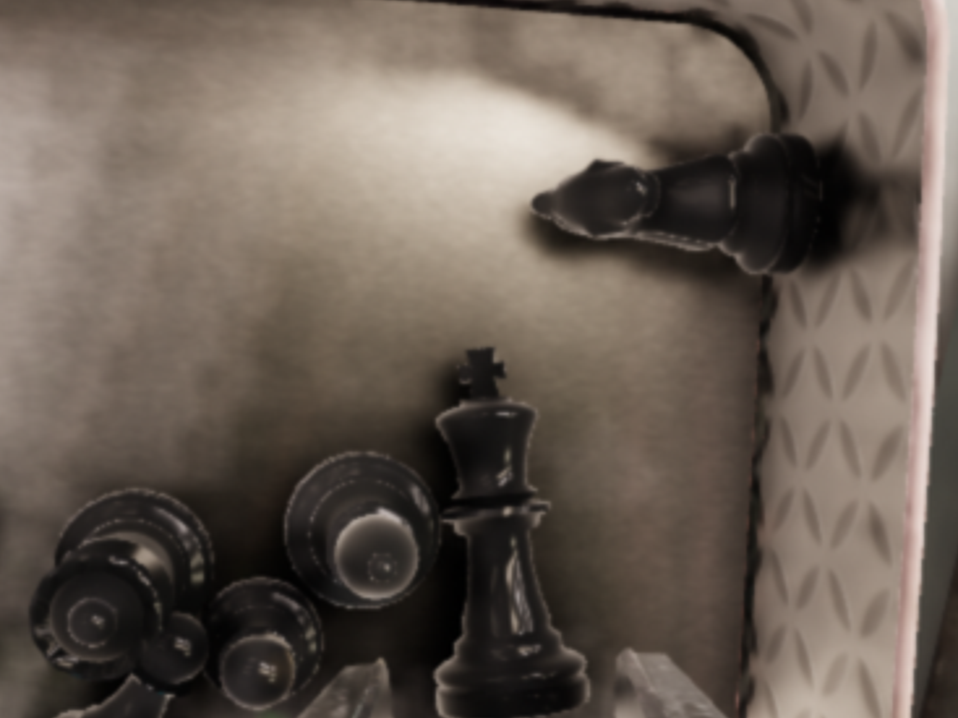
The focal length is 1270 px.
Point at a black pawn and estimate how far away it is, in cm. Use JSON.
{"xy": [285, 656], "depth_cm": 14.5}
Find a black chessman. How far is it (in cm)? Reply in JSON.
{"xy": [784, 178], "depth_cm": 15.2}
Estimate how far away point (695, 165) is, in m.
0.15
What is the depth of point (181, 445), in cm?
16.2
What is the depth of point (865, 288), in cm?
14.4
